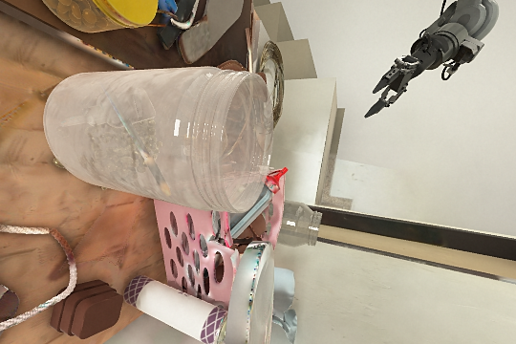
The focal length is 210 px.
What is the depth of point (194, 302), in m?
0.301
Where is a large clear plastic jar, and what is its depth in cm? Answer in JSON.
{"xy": [101, 115], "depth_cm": 16.9}
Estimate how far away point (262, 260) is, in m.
0.155
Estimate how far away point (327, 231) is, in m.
1.389
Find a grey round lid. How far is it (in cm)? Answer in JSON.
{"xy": [252, 278], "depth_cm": 13.9}
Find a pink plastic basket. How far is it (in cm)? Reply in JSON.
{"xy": [224, 288], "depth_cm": 31.5}
